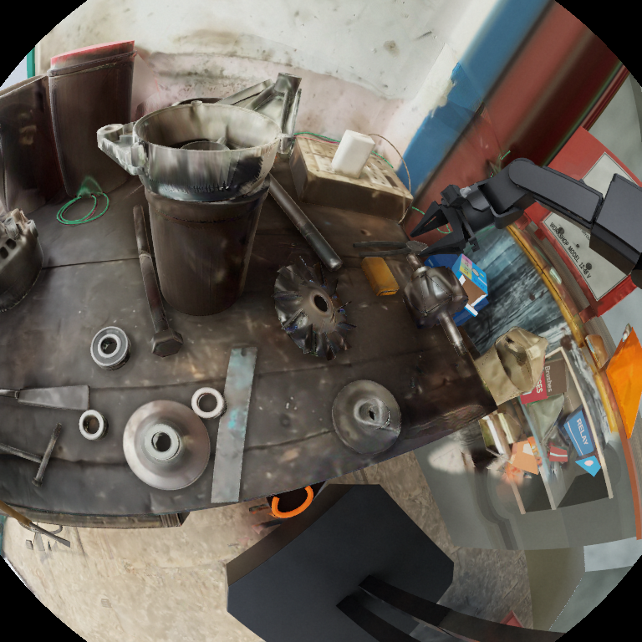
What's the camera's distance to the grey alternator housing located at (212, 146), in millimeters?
approximately 181 mm
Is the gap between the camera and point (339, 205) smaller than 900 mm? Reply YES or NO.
YES
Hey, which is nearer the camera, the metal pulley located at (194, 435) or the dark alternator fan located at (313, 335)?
the metal pulley
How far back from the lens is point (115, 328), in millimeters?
approximately 207 mm
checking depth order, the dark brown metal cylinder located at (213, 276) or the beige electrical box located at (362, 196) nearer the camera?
the dark brown metal cylinder
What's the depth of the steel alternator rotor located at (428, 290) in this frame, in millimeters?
approximately 299 mm
